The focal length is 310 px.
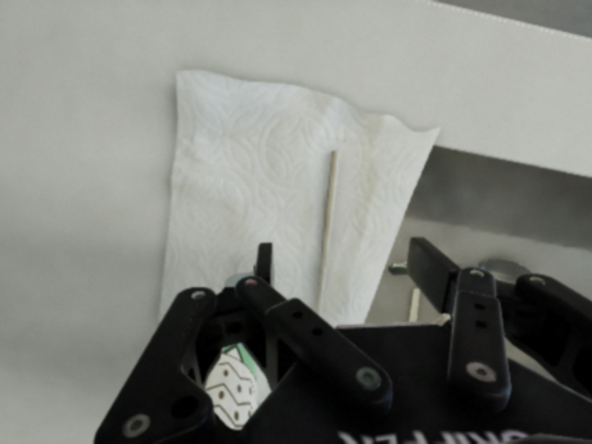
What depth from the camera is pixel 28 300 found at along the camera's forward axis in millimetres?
263

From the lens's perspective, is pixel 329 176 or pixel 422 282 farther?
pixel 329 176

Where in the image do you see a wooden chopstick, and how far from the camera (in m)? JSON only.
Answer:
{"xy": [334, 168], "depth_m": 0.225}

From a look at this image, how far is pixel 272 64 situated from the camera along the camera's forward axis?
20.9 cm

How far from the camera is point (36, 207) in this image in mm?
236

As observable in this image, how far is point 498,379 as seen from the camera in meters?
0.069

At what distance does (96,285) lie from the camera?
26.0 centimetres

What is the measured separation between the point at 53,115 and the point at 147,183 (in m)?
0.077

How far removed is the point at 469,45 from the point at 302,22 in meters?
0.111

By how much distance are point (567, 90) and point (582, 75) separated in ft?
0.040

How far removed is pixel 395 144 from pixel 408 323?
0.521ft

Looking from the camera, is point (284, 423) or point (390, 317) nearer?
point (284, 423)

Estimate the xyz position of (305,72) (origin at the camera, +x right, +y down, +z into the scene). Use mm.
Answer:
(7, -101, 211)

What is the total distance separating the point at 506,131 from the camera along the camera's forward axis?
22.8cm

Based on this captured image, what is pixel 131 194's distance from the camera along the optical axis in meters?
0.235

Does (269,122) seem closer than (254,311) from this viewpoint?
No

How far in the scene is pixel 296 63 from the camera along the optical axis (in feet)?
0.685

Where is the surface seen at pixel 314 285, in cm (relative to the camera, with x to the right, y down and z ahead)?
(1.5, 5.3, 26.2)
